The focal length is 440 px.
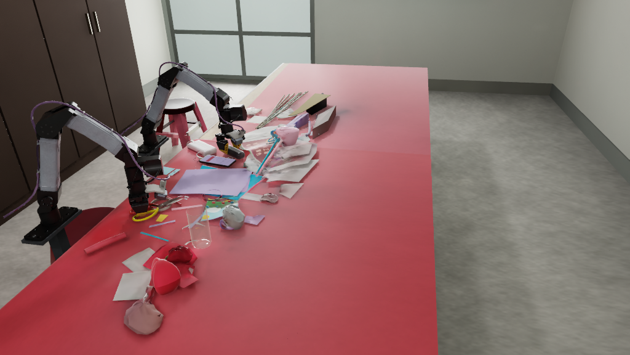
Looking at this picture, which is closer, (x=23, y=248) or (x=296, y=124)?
(x=296, y=124)

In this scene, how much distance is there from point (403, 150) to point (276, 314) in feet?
3.875

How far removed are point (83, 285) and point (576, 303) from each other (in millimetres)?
2223

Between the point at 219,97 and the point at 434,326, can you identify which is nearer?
the point at 434,326

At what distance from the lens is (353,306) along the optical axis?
123.2 cm

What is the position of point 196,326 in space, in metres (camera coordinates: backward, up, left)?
(-1.176, -0.395, 0.315)

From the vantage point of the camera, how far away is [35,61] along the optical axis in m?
3.054

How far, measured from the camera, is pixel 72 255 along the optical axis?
1.449 meters

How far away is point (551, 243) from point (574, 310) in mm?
562

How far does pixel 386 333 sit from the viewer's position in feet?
3.766

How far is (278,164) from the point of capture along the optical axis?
1.963 m

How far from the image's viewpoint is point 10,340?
1141 millimetres

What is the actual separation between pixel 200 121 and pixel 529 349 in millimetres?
2882

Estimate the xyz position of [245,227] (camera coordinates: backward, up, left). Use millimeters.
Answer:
(-1580, -177, 248)

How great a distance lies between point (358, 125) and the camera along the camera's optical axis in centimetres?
243.0

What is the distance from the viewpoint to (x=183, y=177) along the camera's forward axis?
1.908 metres

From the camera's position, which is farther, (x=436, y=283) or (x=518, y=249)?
(x=518, y=249)

